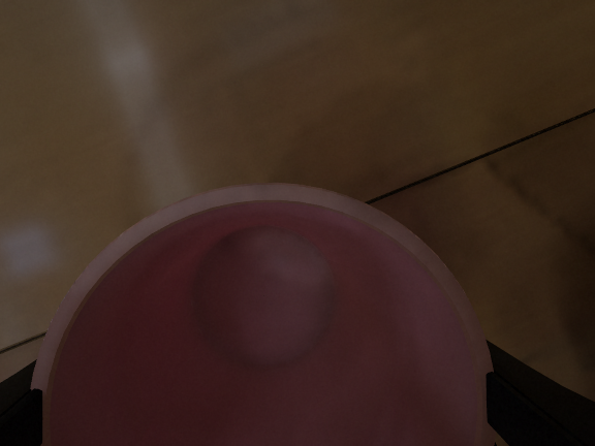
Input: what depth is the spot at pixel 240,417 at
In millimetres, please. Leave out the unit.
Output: 130
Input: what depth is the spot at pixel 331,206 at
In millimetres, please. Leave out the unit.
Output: 70
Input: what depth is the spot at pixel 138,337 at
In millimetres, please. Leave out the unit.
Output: 107
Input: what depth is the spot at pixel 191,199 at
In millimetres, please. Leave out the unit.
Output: 68
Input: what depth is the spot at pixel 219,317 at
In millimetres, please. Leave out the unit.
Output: 165
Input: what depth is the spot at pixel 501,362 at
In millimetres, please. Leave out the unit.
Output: 76
